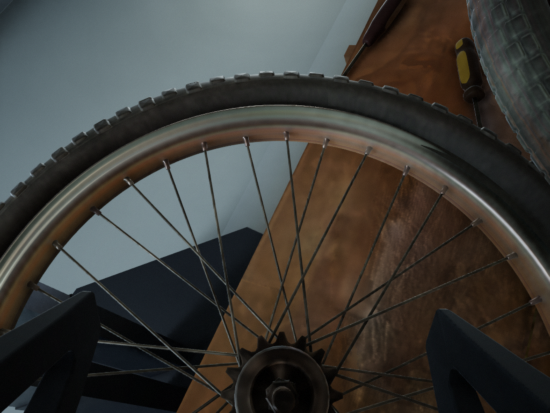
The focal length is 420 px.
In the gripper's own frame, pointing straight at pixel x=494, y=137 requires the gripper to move down.
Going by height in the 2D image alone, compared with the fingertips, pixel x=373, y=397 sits lower.
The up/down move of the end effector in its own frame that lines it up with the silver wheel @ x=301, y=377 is 12.3 centimeters down.
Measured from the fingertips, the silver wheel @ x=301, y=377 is 14.7 centimeters away.
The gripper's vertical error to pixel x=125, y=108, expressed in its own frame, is 1.8 centimeters down.
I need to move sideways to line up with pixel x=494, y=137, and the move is 16.2 centimeters to the right.
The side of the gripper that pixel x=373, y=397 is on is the right.
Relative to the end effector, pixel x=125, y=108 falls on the left.
